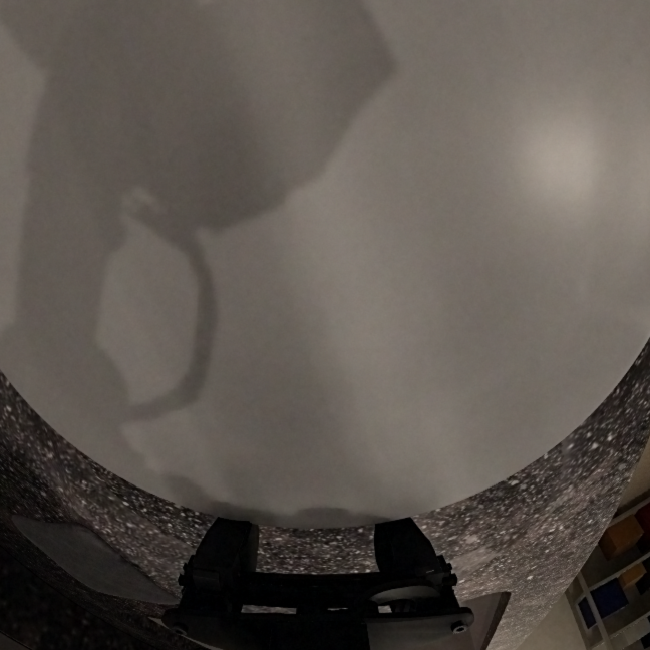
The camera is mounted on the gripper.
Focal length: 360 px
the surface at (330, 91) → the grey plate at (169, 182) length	5 cm
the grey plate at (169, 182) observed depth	8 cm
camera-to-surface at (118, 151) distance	8 cm
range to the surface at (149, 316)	10 cm
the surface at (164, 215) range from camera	9 cm
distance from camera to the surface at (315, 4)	6 cm
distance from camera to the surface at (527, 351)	10 cm
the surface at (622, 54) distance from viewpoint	6 cm
